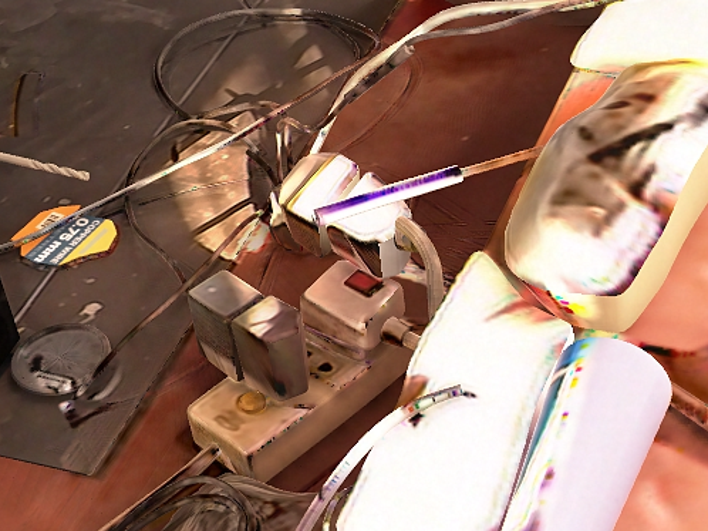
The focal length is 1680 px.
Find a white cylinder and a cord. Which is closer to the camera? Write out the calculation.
White cylinder: pixel (617, 386), depth: about 55.6 cm
Cord: pixel (229, 14), depth: about 117.5 cm
Depths: 55.6 < 117.5
Closer: white cylinder
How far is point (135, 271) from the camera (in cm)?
100.2
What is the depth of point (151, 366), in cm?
94.0
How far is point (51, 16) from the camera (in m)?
1.220
